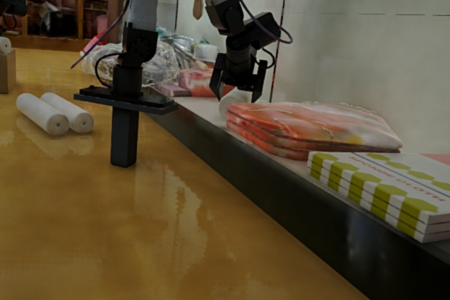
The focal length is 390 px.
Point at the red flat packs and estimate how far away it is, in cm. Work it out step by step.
Pixel: (370, 128)
Opposite edges: (234, 113), (389, 128)
Span in pixels = √((389 − 234)² + (128 − 113)²) = 156 px
True span ≈ 30.3 cm
Distance from the camera = focal length × true span ÷ span in pixels = 390 × 30.3 ÷ 156 = 75.8 cm
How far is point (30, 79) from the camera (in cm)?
184.6
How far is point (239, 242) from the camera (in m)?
0.610
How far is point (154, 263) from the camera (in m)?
0.533
